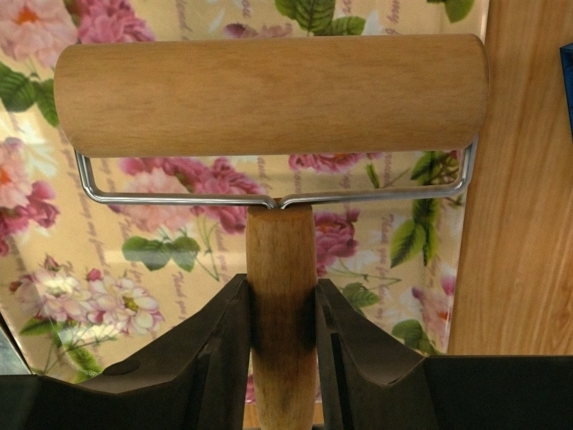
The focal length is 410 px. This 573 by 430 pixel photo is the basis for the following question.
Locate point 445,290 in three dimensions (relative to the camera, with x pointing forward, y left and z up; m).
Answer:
(0.184, -0.071, -0.034)

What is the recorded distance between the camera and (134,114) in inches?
3.99

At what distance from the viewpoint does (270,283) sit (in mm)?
125

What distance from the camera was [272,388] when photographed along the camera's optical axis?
139mm

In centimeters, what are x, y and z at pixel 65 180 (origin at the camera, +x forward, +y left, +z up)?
(18.1, 9.8, 1.5)

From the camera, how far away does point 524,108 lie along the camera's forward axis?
16.2 cm

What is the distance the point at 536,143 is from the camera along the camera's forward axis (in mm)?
168

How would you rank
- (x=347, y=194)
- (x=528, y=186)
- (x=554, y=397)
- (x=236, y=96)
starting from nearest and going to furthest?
(x=554, y=397) → (x=236, y=96) → (x=347, y=194) → (x=528, y=186)

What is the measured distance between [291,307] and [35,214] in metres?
0.136

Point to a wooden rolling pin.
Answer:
(391, 101)

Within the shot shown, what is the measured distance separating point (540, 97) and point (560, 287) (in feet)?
0.316

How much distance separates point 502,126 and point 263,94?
114 mm

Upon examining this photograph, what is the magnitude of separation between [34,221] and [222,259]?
0.291ft

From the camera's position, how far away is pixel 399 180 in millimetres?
174

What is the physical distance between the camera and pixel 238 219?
18.6 cm

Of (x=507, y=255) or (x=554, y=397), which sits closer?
(x=554, y=397)

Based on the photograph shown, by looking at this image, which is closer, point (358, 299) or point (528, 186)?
point (528, 186)

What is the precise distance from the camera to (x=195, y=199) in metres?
0.124
